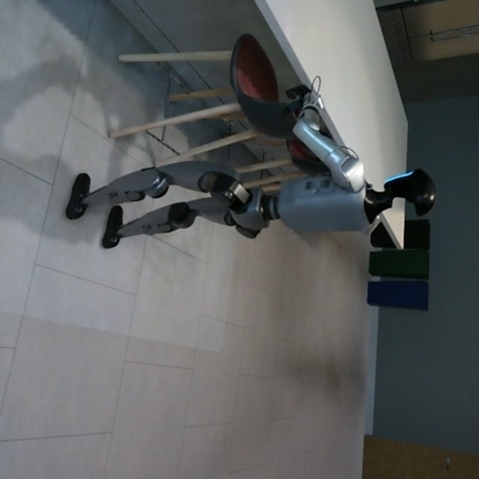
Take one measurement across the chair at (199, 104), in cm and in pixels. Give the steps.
Physical size ~ 42.6 cm
Opposite edges: (190, 52), (207, 150)
Size in pixels = sqrt((207 - 190)**2 + (150 - 52)**2) = 99 px
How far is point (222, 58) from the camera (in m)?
2.01
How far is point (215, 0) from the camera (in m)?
2.07
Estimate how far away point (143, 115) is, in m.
2.35
